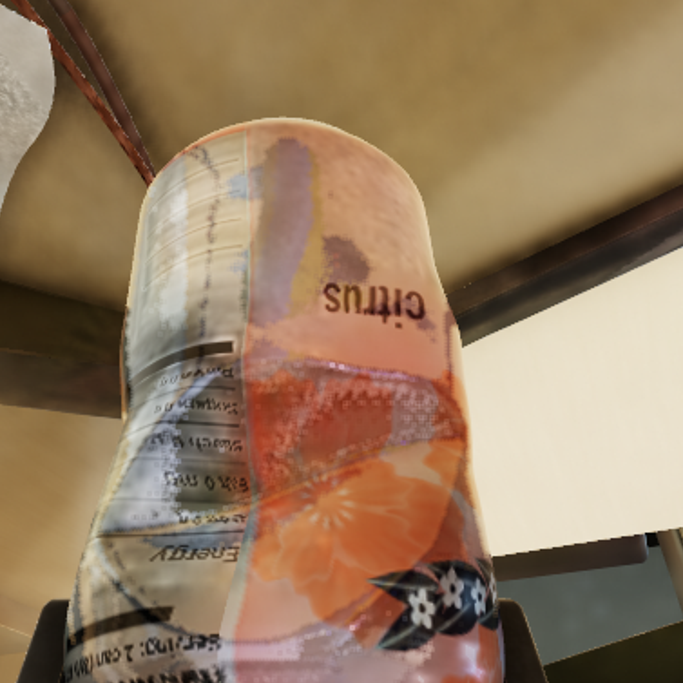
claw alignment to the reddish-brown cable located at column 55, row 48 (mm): 60 left; 78 up
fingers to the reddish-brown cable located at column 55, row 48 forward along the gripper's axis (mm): 105
